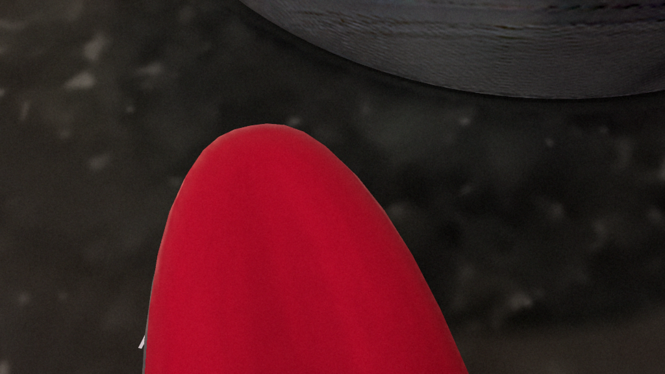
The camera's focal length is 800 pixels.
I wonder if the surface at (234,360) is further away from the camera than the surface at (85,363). Nope.
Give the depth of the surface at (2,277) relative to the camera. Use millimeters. 198 mm.
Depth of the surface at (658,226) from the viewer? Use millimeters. 202 mm.
